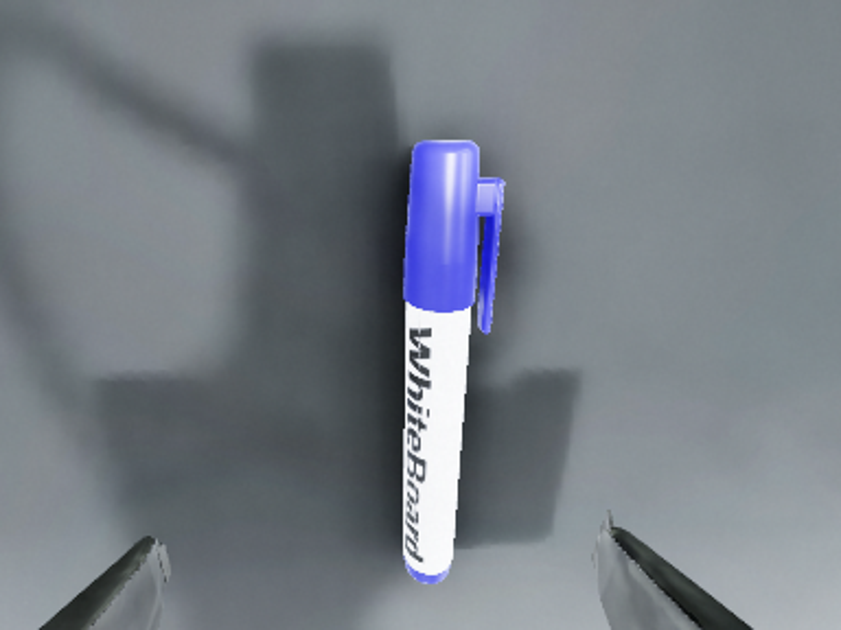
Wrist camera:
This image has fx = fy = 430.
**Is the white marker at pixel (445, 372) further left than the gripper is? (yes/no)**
No.

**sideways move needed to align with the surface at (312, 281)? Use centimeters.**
1.8 cm left, more or less.

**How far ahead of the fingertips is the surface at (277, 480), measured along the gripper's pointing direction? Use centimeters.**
Estimated 4.3 cm.

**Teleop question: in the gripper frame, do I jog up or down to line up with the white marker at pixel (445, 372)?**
For pointing at the white marker at pixel (445, 372), the required vertical shift in the gripper frame is up.

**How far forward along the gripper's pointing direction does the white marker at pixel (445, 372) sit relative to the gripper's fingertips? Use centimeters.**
The white marker at pixel (445, 372) is 3.0 cm ahead.

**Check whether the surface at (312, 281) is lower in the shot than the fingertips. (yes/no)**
No.

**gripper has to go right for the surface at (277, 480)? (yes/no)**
No.

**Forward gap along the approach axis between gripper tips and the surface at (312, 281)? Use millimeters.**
Around 48 mm forward.

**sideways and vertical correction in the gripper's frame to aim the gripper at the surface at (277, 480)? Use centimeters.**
To center the surface at (277, 480) on the tool axis, the gripper moves 3.3 cm left and 2.5 cm down.

